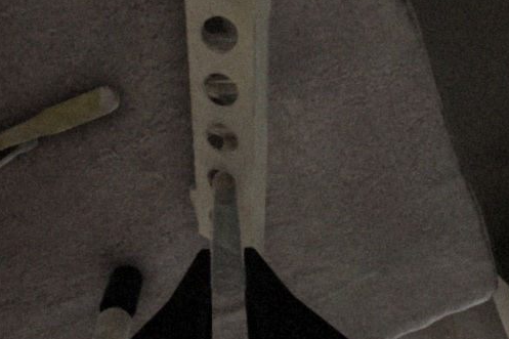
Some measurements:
Estimate how far the white stirring stick seen at (29, 143) sits to the left or right of the gripper tips.
A. 4.2 in to the left
B. 4.2 in to the right
Answer:
A
How far is the white stirring stick seen at (29, 143) in front of your fingers, counting only the direction they point?
A. 2.1 in
B. 11.8 in
C. 6.6 in
D. 3.7 in
Answer:
D
What's the fingertip-to-target distance if the target is the white test tube rack seen at (238, 51)?
A. 1.5 in
B. 0.7 in
C. 5.8 in
D. 2.9 in
Answer:
D
whats the distance to the yellowish pipette seen at (77, 114) from the gripper fingers
A. 4.4 in
B. 7.1 in
C. 2.8 in
D. 11.3 in
Answer:
A
